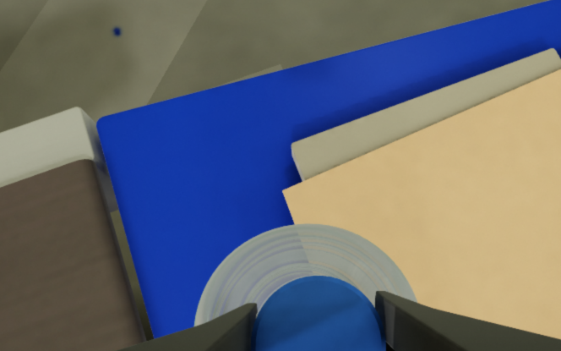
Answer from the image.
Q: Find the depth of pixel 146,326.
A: 134.0 centimeters
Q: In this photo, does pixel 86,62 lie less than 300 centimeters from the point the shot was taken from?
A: yes
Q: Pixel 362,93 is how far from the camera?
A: 54.5 centimeters
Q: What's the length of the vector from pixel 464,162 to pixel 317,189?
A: 13.2 centimeters
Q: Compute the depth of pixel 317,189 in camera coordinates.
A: 48.6 centimeters
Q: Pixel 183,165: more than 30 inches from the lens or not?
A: no
